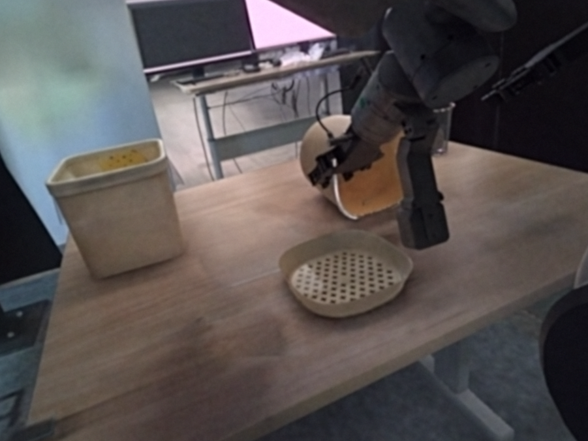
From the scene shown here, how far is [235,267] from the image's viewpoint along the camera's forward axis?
1.704ft

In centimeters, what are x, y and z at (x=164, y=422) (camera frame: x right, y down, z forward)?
(-10.7, 16.7, 31.9)

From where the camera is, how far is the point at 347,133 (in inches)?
17.65

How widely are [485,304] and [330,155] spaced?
241 millimetres

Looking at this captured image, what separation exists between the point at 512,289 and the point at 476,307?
50 mm

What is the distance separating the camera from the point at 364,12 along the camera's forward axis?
0.871 ft

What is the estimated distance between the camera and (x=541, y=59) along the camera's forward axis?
1.476 ft

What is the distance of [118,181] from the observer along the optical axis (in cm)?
48.7

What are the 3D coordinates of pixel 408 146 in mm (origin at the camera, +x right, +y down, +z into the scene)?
(105, -69, 366)

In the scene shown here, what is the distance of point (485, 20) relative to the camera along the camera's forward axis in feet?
0.868

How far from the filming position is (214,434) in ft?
1.001

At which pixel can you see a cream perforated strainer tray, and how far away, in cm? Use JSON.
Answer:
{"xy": [314, 277], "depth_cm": 46.9}

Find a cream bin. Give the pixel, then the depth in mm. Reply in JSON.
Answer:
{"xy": [108, 249], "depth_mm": 522}

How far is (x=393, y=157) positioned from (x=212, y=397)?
0.465 meters

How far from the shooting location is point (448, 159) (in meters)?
0.776

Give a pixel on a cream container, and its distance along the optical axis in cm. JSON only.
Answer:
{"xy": [132, 196], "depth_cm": 50.0}

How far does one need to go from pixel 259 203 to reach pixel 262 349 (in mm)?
357

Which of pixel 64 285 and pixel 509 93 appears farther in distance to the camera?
pixel 64 285

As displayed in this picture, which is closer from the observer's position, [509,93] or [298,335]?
[298,335]

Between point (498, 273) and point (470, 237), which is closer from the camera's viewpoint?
point (498, 273)
